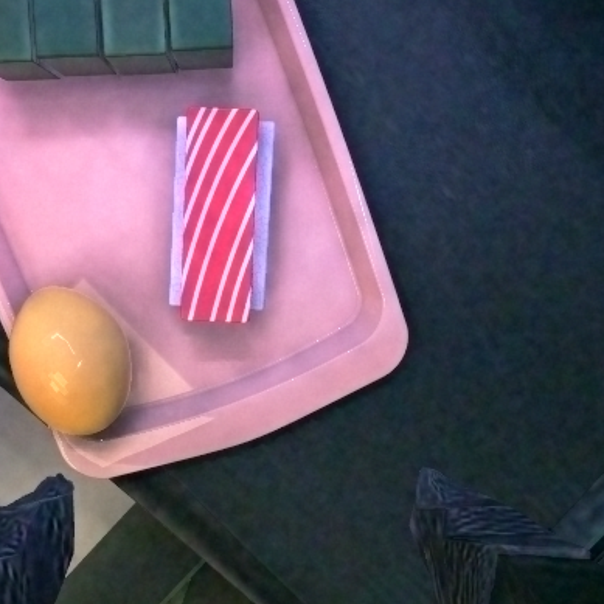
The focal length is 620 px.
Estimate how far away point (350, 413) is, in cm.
26.5
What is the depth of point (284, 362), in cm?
25.8
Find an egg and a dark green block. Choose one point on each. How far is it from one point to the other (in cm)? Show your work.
Egg: pixel (58, 357), depth ≈ 21.5 cm
Dark green block: pixel (204, 8), depth ≈ 20.9 cm
Difference in the image plane ≈ 12.9 cm
Depth difference = 21.5 − 20.9 = 0.6 cm
Distance = √(difference in the image plane² + depth difference²) = √(12.9² + 0.6²) = 12.9 cm
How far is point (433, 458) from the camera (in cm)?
26.7
